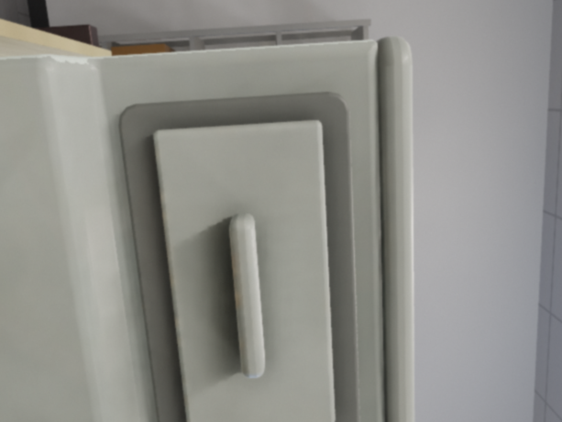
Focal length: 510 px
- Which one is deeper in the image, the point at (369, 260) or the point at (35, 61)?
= point at (369, 260)
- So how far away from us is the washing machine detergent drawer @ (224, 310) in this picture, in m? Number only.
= 0.159
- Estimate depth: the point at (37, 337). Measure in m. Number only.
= 0.149
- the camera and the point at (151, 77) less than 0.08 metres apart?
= No.
